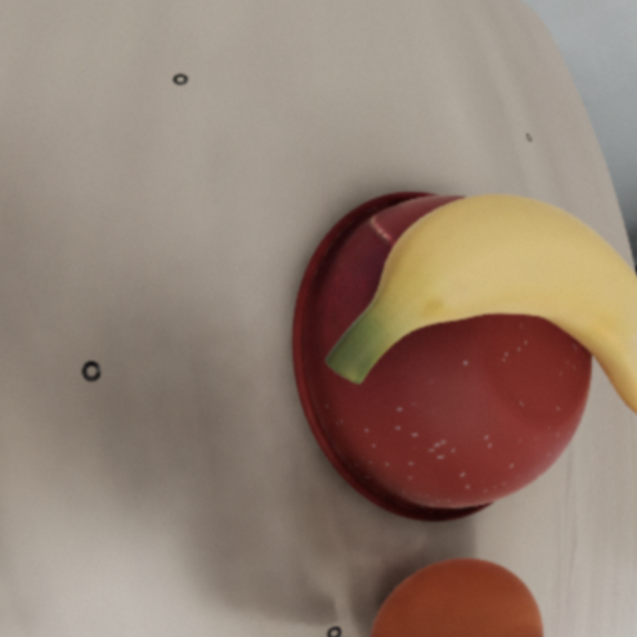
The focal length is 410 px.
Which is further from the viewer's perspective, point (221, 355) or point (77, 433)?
point (221, 355)

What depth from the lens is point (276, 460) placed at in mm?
149

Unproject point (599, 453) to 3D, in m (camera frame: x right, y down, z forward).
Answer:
(0.200, 0.096, 0.235)

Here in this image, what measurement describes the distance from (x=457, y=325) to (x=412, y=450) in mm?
45

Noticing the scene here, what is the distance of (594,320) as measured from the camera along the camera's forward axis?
0.374ft

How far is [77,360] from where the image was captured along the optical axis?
0.128 m

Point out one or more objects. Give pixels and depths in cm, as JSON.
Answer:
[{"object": "banana", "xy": [482, 270], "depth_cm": 9.4}]

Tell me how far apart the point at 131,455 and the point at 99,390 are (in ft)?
0.082

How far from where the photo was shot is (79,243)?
135 mm

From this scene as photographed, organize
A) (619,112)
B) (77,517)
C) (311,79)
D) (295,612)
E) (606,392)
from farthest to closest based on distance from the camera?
(619,112) → (606,392) → (311,79) → (295,612) → (77,517)

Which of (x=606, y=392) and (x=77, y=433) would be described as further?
(x=606, y=392)

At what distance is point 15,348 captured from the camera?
0.119 metres

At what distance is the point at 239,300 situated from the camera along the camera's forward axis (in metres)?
0.157

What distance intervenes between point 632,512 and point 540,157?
308 mm

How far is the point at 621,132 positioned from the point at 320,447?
92.7 cm

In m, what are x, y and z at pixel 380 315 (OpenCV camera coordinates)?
(0.014, -0.001, 0.095)

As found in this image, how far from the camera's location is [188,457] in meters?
0.137

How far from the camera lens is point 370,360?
0.310ft
